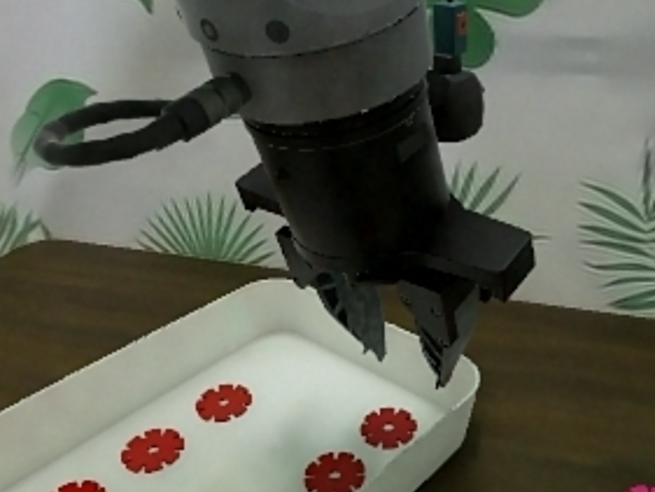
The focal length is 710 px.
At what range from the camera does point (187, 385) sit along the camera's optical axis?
45.2cm

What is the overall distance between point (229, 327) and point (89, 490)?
12.8cm

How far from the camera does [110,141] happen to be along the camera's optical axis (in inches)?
8.38

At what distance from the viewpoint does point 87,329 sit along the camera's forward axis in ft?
1.714

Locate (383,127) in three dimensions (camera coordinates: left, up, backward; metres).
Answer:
(-0.020, 0.039, -0.240)

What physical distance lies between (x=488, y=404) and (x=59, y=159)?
0.928ft

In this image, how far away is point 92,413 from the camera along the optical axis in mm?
416

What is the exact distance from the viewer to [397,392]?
0.424 meters

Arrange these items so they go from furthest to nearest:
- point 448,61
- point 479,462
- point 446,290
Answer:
1. point 479,462
2. point 448,61
3. point 446,290

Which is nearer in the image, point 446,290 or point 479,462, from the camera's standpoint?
point 446,290

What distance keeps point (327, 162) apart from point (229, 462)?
0.211 meters

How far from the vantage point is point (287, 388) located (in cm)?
44.0

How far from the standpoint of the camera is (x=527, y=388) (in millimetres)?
419

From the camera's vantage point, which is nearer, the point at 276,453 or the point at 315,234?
the point at 315,234

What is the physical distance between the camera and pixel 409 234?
0.267 metres

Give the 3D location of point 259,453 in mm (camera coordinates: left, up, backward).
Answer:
(34, -114, -394)

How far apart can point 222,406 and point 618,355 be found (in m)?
0.251
